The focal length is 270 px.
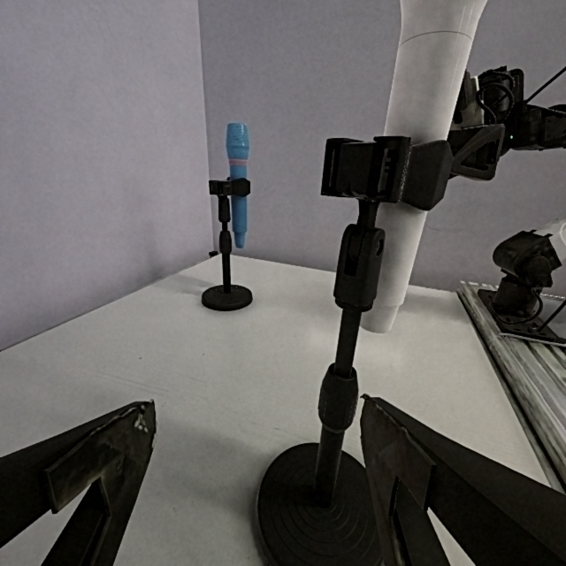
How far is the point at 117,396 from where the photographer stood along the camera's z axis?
34.3 cm

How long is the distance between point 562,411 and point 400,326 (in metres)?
0.241

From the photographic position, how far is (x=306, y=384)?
37.8 centimetres

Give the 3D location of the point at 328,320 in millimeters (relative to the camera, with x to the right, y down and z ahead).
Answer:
(90, 74, 542)

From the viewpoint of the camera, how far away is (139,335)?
18.33 inches

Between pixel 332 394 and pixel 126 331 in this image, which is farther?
pixel 126 331

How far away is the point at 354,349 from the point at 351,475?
0.158 m

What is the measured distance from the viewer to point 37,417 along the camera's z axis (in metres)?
0.310

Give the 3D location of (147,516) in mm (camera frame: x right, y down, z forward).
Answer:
(-113, 194, 228)

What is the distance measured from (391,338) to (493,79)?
16.73 inches

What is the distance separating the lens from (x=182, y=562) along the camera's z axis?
20.3cm

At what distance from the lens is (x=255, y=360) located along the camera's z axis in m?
0.419

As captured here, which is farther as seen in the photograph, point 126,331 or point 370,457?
point 126,331

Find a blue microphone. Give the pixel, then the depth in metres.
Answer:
(238, 141), 0.500 metres

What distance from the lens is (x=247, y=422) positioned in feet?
1.040

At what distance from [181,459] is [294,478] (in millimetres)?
115

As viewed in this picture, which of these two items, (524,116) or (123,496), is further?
(524,116)

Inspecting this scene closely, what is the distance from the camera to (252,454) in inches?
11.10
